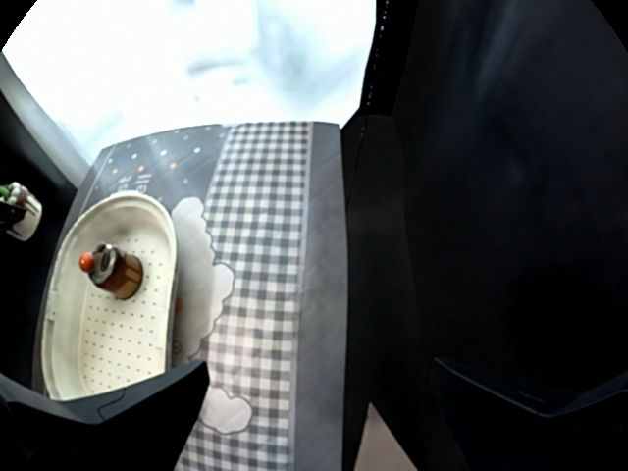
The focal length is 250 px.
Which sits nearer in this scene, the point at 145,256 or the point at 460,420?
the point at 460,420

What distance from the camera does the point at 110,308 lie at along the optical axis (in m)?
0.237

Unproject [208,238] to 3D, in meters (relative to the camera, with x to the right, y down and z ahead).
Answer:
(-0.129, 0.004, 0.287)

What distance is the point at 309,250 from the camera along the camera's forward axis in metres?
0.281

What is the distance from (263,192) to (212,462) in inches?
13.00

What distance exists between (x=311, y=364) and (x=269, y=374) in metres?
0.044

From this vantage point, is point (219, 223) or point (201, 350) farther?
point (219, 223)

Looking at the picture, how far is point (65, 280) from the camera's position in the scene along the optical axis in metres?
0.214

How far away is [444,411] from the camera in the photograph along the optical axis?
0.064 meters

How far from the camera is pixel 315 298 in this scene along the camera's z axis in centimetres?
25.8

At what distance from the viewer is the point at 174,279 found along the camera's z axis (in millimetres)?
216

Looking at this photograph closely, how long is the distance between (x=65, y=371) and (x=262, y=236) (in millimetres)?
338

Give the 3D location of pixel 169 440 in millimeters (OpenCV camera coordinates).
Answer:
(-43, 60, 47)

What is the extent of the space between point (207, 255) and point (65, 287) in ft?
0.733

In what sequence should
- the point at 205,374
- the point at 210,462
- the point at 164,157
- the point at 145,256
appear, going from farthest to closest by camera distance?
the point at 164,157 → the point at 145,256 → the point at 210,462 → the point at 205,374

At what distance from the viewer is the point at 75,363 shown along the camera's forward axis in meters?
0.194

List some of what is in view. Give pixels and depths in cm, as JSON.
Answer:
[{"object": "chocolate cake", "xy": [108, 262], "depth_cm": 20.4}, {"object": "cream cake", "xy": [33, 211], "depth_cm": 17.2}]

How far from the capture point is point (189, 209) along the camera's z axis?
1.001ft
